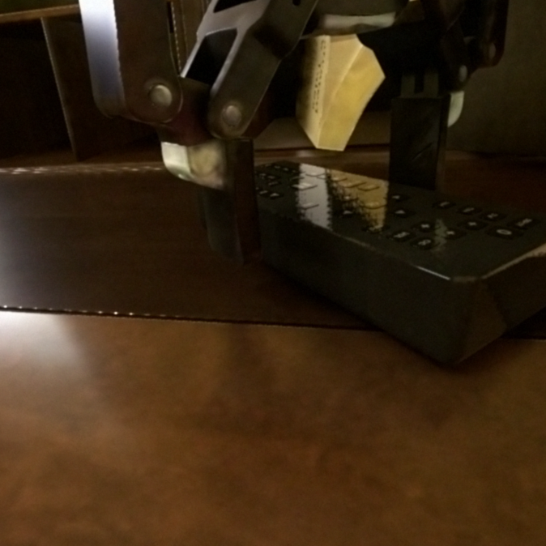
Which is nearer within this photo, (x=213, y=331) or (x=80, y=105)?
(x=213, y=331)

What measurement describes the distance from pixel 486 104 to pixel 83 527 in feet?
1.059

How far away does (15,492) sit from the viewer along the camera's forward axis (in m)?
0.088

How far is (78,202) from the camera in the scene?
0.853 ft

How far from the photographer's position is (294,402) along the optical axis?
105 millimetres

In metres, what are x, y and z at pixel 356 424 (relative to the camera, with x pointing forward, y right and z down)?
(0.099, 0.019, 0.035)

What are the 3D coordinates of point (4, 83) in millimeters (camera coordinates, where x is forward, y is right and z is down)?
(410, -298, -210)

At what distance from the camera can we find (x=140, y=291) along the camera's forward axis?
5.87 inches

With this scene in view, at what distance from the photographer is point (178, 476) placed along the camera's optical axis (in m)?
0.090

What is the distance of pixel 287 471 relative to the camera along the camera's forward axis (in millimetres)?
91

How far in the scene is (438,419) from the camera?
0.100 metres

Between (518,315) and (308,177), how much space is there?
0.323 feet

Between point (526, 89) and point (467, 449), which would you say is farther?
point (526, 89)

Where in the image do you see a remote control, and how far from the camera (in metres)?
[376,269], 0.113 metres

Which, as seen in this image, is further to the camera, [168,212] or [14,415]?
[168,212]

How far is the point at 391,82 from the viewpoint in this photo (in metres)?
0.161

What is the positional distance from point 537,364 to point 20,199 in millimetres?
308

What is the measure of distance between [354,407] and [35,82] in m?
0.541
